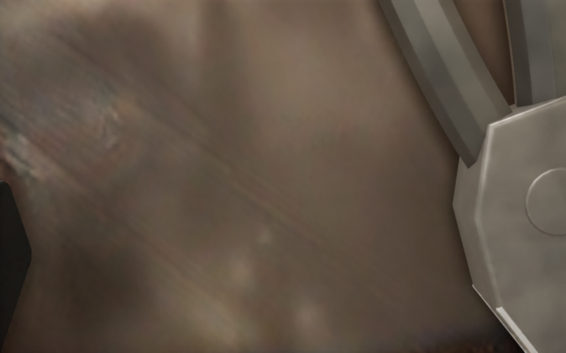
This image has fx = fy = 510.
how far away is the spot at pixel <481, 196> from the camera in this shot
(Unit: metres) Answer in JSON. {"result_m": 0.072}
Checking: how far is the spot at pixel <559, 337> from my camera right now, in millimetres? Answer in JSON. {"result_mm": 74}
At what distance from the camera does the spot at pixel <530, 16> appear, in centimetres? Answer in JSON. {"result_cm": 7.0}
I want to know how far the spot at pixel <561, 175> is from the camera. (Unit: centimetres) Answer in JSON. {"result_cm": 7.1}
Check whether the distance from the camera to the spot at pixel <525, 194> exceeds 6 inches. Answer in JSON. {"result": false}
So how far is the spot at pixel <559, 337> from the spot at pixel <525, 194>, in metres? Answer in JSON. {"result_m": 0.022}
